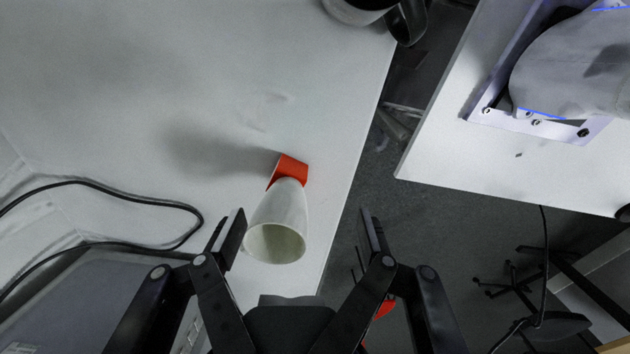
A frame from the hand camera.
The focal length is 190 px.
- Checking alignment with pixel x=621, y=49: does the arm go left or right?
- Right.
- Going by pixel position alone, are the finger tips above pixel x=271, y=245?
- Yes.
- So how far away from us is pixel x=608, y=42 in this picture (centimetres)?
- About 24.7 cm.
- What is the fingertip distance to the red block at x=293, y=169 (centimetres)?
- About 13.7 cm.
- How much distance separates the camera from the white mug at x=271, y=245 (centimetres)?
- About 24.0 cm.
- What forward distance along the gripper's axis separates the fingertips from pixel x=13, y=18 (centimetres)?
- About 18.0 cm.
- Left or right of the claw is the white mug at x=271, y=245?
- Left.
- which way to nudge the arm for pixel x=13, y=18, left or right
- Left.
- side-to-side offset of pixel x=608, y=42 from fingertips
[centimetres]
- 39.3 cm right.
